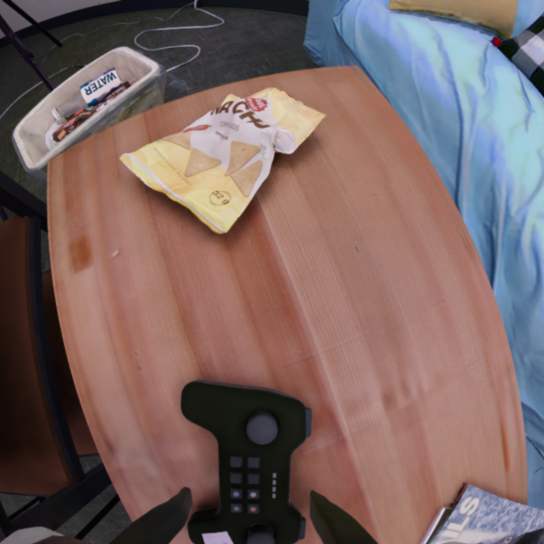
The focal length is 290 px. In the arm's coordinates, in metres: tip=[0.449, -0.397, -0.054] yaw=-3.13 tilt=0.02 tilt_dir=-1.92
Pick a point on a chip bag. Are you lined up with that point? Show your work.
Chip bag: at (225, 176)
Where the gripper would land: (249, 483)
Gap right in the image ≈ -0.025 m
Gap up in the image ≈ 0.257 m
Image right, in the arm's axes = (cos(yaw), sin(yaw)) = (cos(-3.13), sin(-3.13)) = (-1.000, -0.012)
Image up, in the arm's axes = (-sin(yaw), cos(yaw)) = (0.012, -1.000)
Move = gap right × image right + gap up × image up = -0.025 × (-1.000, -0.012) + 0.257 × (0.012, -1.000) = (0.028, -0.257) m
New position = tip + move = (0.449, -0.397) + (0.028, -0.257) = (0.477, -0.654) m
Length of the move = √(0.028² + (-0.257)²) = 0.259 m
Lined up (within 0.02 m)? 0.259 ≥ 0.02, so no
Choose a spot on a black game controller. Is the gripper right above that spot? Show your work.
Black game controller: at (260, 470)
Where the gripper would land: (249, 483)
Gap right in the image ≈ 0.008 m
Gap up in the image ≈ 0.010 m
Image right, in the arm's axes = (cos(yaw), sin(yaw)) = (cos(-3.13), sin(-3.13)) = (-1.000, -0.012)
Image up, in the arm's axes = (-sin(yaw), cos(yaw)) = (0.012, -1.000)
Move = gap right × image right + gap up × image up = 0.008 × (-1.000, -0.012) + 0.010 × (0.012, -1.000) = (-0.008, -0.010) m
New position = tip + move = (0.449, -0.397) + (-0.008, -0.010) = (0.441, -0.407) m
Length of the move = √((-0.008)² + (-0.010)²) = 0.013 m
Lined up (within 0.02 m)? 0.013 < 0.02, so yes
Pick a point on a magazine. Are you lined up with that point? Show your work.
Magazine: at (433, 527)
Where the gripper would land: (249, 483)
Gap right in the image ≈ 0.195 m
Gap up in the image ≈ -0.102 m
Image right, in the arm's axes = (cos(yaw), sin(yaw)) = (cos(-3.13), sin(-3.13)) = (-1.000, -0.012)
Image up, in the arm's axes = (-sin(yaw), cos(yaw)) = (0.012, -1.000)
Move = gap right × image right + gap up × image up = 0.195 × (-1.000, -0.012) + (-0.102) × (0.012, -1.000) = (-0.196, 0.100) m
New position = tip + move = (0.449, -0.397) + (-0.196, 0.100) = (0.253, -0.297) m
Length of the move = √((-0.196)² + 0.100²) = 0.220 m
Lined up (within 0.02 m)? 0.220 ≥ 0.02, so no
